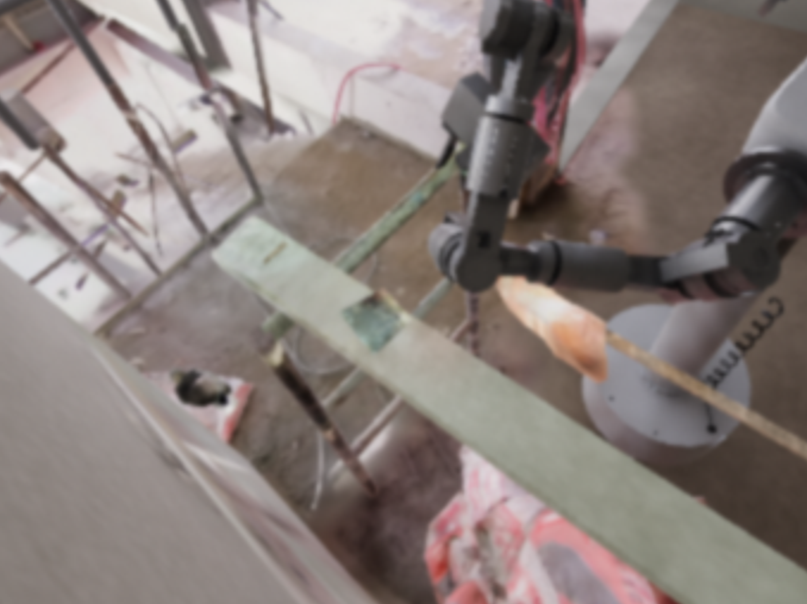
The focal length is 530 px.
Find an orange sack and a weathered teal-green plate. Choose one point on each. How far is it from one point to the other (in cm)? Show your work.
Orange sack: pixel (551, 319), depth: about 137.8 cm
Weathered teal-green plate: pixel (384, 315), depth: about 89.4 cm
Difference across the image: about 38.1 cm
Depth difference = 137.8 - 89.4 = 48.4 cm
Straight-line distance = sqrt(difference across the image^2 + depth difference^2) = sqrt(38.1^2 + 48.4^2) = 61.6 cm
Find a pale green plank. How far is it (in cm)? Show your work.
Pixel: (612, 486)
Edge pixels: (583, 532), (631, 458)
Apparent size = sqrt((631 - 583)^2 + (532 - 458)^2) = 88 px
Real size: about 11.7 cm
Depth = focal length * real size / apparent size = 530 * 11.7 / 88 = 70.5 cm
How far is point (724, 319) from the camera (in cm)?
136.9
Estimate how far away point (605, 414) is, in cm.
179.2
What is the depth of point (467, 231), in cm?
69.0
